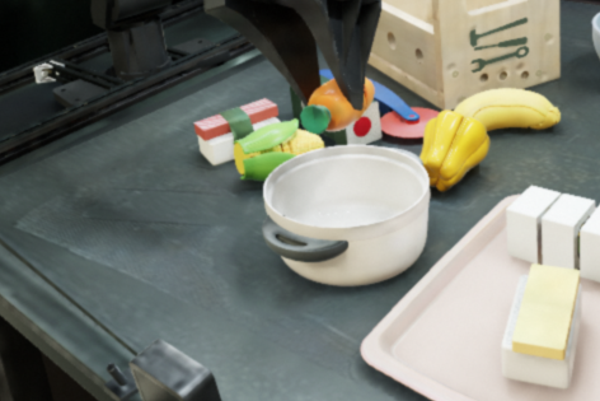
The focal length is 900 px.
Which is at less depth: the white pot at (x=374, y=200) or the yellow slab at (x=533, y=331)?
The yellow slab
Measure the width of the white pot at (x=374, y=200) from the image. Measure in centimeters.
Around 10.8 cm
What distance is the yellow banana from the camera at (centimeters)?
Around 76.5 cm
